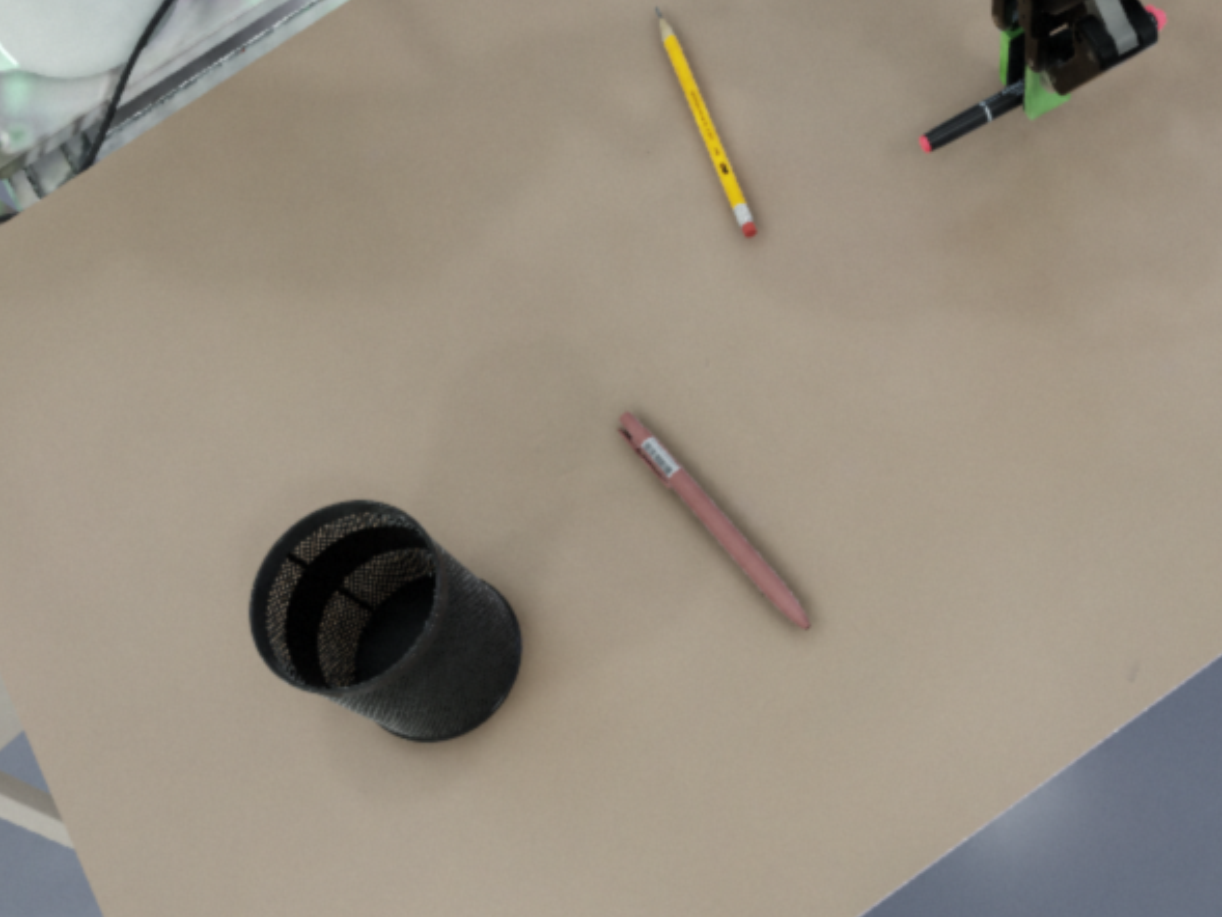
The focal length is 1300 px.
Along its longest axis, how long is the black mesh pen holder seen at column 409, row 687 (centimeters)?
Estimated 12.4 centimetres.
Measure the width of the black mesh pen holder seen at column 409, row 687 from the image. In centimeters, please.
Close to 7.8 centimetres.
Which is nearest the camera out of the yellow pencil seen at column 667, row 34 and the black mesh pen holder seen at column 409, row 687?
That's the black mesh pen holder.
